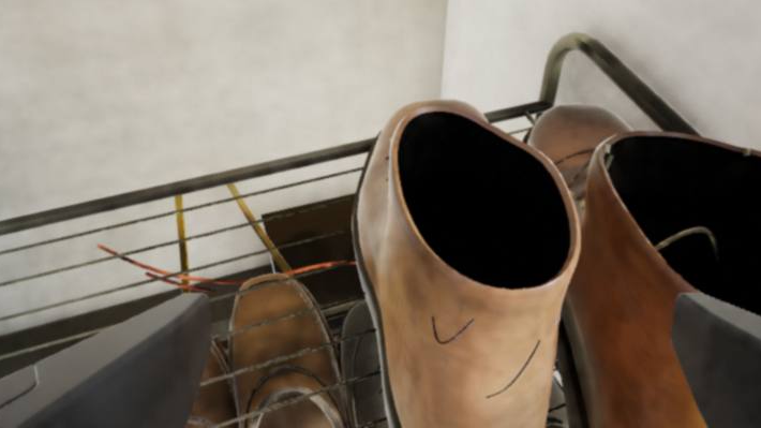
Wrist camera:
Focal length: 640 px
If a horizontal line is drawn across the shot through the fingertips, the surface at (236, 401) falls below it.
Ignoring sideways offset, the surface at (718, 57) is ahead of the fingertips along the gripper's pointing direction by 11 inches.
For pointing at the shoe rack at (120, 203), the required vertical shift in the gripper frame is down.
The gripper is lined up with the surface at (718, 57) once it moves 7 inches right and 1 inch up.
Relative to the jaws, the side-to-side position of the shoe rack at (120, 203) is 8 inches left.
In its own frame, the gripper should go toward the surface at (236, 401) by 6 inches left and 10 inches down.
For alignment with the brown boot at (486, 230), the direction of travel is right.
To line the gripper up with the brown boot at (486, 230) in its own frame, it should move 2 inches right and 4 inches down.
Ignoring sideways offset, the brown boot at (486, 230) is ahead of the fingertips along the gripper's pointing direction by 11 inches.
